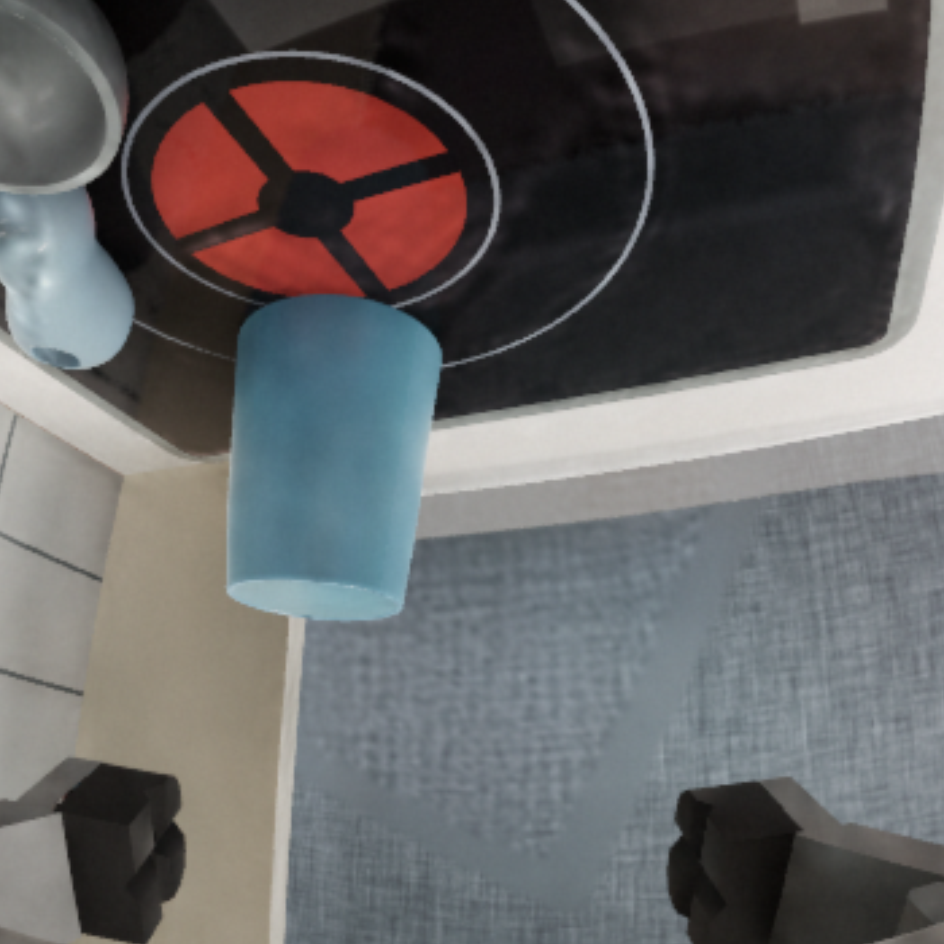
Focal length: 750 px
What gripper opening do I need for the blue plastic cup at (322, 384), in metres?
About 0.035 m.
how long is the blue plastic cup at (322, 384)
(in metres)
around 0.061 m
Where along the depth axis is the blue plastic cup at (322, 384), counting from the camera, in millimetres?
Looks like 130 mm.
